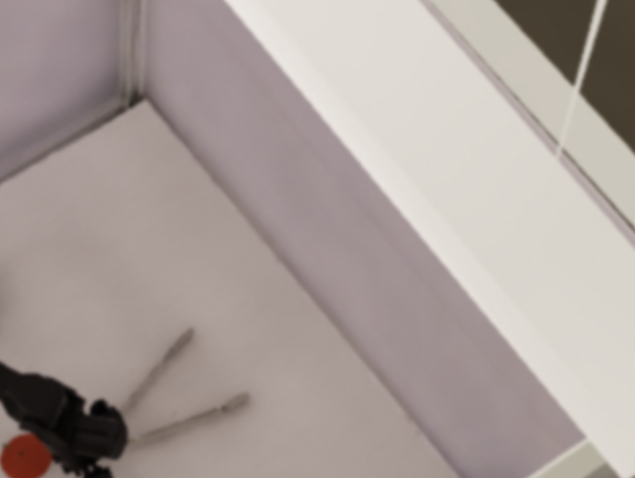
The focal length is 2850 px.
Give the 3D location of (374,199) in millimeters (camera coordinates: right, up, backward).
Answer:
(83, 58, -4139)

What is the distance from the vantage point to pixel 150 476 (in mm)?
4370

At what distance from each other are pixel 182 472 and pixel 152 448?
0.062 m

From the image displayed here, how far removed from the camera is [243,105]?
4385 mm

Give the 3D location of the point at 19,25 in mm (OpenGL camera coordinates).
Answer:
(-459, 329, -4368)

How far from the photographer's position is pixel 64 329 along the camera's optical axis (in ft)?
14.701

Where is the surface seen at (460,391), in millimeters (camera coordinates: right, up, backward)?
(212, -226, -4252)

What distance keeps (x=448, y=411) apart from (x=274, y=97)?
1.797 feet

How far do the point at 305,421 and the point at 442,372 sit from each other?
0.273m

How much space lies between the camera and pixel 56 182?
4608 millimetres

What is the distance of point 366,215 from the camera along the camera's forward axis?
13.776ft

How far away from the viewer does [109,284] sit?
4525mm

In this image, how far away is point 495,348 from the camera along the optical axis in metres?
4.053

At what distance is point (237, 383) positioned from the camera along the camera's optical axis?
4457 millimetres

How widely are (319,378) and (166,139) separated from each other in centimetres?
49.5

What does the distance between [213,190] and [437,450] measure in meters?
0.565

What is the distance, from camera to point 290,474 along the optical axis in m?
4.388
